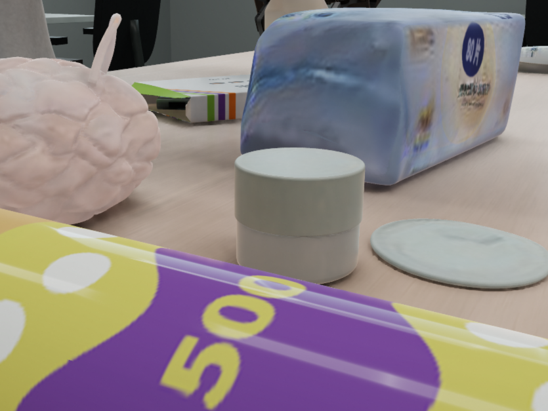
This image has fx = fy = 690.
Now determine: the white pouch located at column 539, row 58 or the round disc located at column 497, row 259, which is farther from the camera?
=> The white pouch
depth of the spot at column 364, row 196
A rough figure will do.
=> 39 cm
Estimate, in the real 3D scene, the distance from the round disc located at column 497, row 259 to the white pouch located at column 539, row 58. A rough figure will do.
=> 80 cm
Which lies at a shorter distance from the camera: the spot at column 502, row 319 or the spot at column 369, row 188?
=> The spot at column 502, row 319
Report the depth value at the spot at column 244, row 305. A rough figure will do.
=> 11 cm
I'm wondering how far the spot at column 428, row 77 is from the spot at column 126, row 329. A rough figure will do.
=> 33 cm
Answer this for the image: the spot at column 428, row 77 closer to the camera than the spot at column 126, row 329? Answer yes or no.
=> No
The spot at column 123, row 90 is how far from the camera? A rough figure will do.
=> 34 cm
